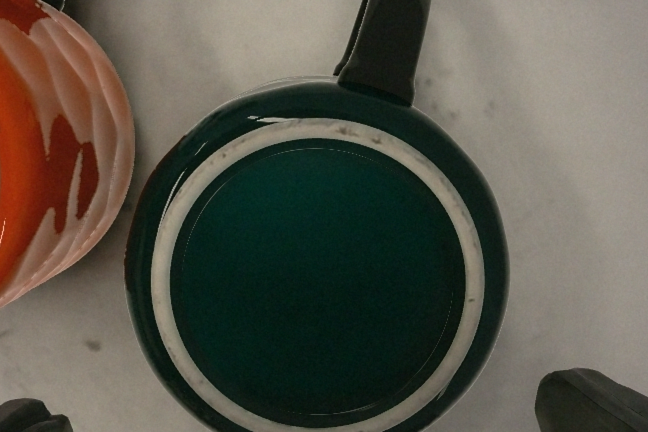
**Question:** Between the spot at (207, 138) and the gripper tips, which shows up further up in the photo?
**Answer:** The spot at (207, 138)

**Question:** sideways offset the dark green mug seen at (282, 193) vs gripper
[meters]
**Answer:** Left 0.002 m

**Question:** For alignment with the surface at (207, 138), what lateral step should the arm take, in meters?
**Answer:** Left 0.017 m

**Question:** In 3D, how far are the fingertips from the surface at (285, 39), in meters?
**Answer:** Approx. 0.133 m

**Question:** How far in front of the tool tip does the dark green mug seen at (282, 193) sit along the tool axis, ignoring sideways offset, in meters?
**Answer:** Approx. 0.043 m

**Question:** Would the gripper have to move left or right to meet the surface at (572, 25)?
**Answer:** Right

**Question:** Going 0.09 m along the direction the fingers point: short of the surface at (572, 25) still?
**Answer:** Yes

